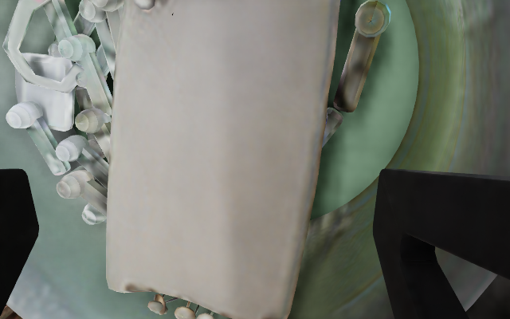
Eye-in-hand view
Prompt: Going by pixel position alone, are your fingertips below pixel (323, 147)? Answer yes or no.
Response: yes

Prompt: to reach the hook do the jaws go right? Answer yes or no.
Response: no

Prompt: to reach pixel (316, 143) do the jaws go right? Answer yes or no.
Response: yes

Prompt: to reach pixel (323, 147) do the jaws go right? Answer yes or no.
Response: yes

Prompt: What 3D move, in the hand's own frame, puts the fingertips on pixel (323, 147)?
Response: 1.9 inches right, 1.6 inches down, 5.5 inches forward

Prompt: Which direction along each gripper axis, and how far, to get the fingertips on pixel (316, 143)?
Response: 1.4 inches right, 0.7 inches down, 3.4 inches forward

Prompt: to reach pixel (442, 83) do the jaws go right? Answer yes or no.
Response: yes

